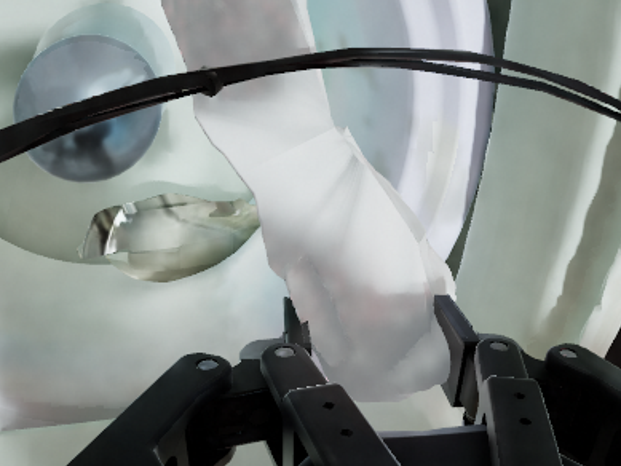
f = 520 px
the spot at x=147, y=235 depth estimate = 461 mm.
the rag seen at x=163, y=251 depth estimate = 477 mm.
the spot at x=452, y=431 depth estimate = 98 mm.
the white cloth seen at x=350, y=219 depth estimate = 150 mm.
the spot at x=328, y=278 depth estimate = 152 mm.
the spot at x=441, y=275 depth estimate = 175 mm.
